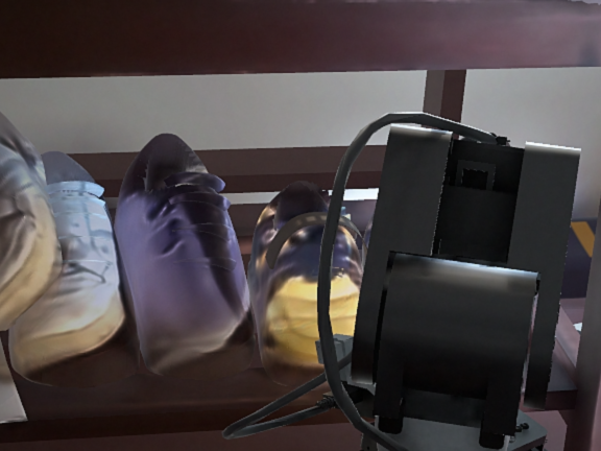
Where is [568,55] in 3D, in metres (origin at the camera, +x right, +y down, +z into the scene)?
(0.165, -0.104, 1.370)

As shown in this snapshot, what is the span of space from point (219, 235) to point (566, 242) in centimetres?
54.8

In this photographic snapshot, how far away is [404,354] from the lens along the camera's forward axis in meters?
1.010

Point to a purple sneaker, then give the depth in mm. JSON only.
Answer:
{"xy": [188, 304], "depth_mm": 1511}

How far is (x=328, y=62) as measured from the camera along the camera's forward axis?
4.383ft

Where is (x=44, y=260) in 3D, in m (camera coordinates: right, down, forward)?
(-0.166, 0.023, 1.449)

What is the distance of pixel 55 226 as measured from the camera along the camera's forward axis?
4.968 ft

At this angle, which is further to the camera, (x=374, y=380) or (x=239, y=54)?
(x=239, y=54)

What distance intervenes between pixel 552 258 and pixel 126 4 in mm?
379

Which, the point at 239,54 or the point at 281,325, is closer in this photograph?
the point at 239,54

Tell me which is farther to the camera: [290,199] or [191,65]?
[290,199]

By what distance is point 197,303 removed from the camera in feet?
4.963

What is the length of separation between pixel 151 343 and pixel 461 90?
1.435 ft

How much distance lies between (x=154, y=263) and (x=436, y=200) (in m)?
0.531

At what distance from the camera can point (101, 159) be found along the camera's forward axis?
1.809 metres

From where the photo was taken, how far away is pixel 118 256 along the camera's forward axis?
1.540m

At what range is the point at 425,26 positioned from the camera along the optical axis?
4.395ft

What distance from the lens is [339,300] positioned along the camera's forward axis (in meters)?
1.525
